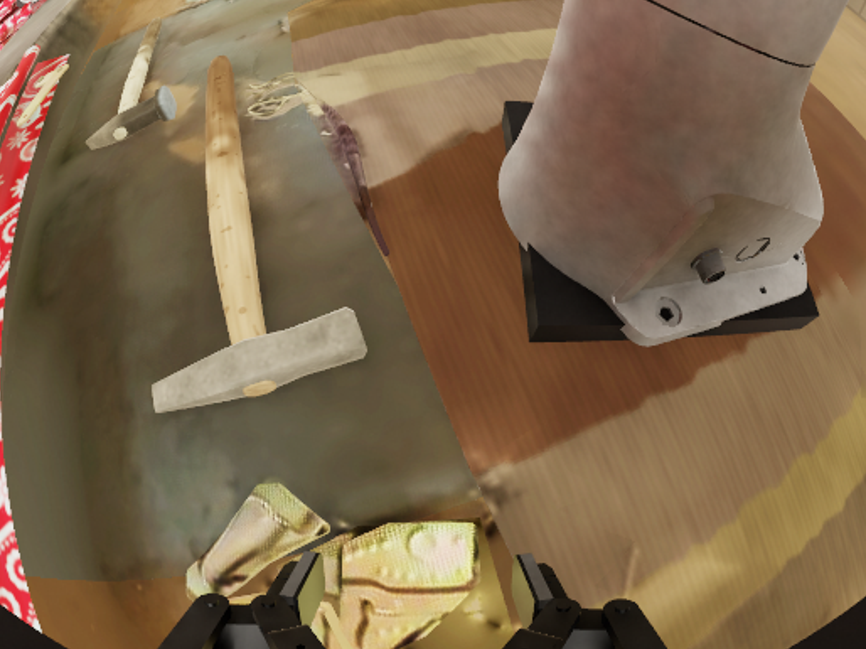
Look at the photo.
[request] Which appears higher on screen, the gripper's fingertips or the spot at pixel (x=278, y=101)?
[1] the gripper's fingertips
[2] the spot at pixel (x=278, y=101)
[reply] [2] the spot at pixel (x=278, y=101)
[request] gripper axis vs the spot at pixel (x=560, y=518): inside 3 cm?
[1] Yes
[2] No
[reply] [2] No
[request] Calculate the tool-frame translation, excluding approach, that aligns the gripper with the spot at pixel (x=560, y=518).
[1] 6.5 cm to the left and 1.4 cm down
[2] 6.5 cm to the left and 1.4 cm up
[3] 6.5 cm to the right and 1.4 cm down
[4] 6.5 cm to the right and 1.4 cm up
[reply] [4] 6.5 cm to the right and 1.4 cm up
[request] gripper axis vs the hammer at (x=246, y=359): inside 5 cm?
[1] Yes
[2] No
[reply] [2] No
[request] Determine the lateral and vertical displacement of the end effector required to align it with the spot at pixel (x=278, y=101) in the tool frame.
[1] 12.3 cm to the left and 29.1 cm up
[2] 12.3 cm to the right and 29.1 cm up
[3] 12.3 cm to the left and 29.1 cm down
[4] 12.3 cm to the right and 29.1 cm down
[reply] [1] 12.3 cm to the left and 29.1 cm up
